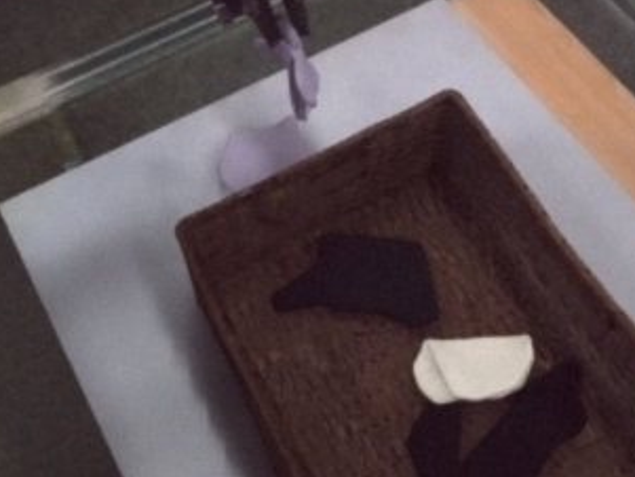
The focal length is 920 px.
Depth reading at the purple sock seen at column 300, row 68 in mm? Approx. 729 mm.
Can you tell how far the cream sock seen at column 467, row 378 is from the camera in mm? Approx. 735 mm.
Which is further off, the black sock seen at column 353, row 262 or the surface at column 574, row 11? The surface at column 574, row 11.
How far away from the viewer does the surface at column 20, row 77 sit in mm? Approx. 1760 mm.
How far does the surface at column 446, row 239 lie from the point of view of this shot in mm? Approx. 827 mm.
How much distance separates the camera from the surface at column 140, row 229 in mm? Approx. 859 mm.
